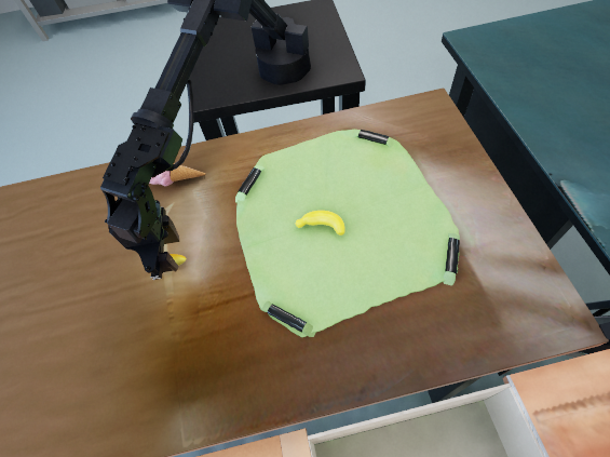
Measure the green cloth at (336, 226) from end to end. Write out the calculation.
Real size ≈ 30.1 cm
Edges: (246, 261), (433, 191)
Size in the image = √((433 − 246)² + (261 − 191)²) = 200 px
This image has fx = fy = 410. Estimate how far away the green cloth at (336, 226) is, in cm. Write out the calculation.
Distance = focal length × real size / size in the image = 410 × 30.1 / 200 = 61.7 cm
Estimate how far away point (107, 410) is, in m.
0.490
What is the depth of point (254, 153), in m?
0.705
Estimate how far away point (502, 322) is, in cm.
50.6
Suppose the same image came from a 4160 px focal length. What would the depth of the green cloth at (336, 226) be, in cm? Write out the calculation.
Distance = focal length × real size / size in the image = 4160 × 30.1 / 200 = 626.1 cm
